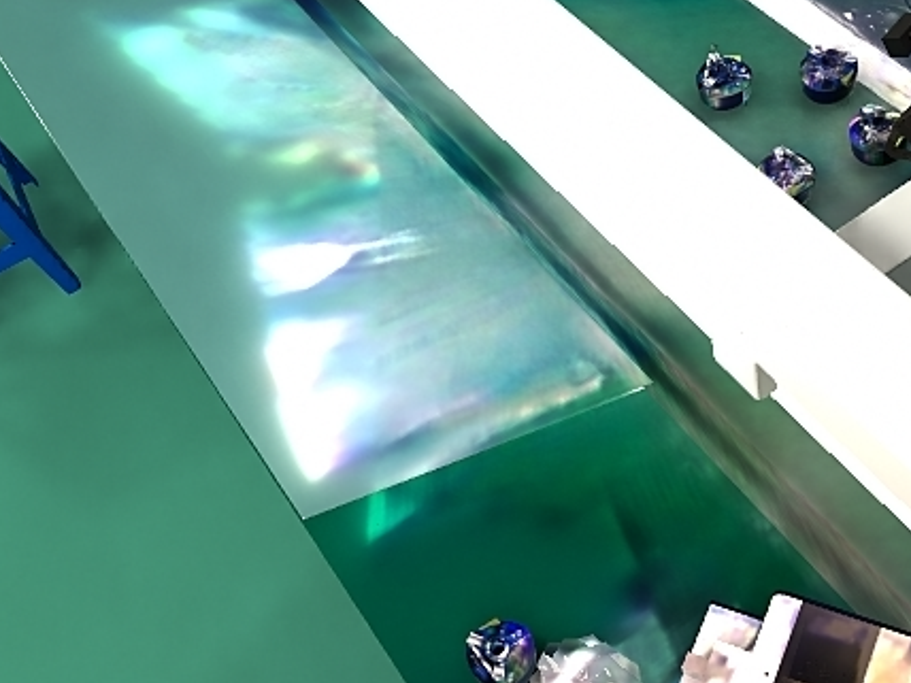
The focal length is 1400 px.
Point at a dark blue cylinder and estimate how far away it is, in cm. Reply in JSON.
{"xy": [722, 88], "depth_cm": 165.1}
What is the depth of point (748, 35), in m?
1.743
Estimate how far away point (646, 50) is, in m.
1.772
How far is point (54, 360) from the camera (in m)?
2.703
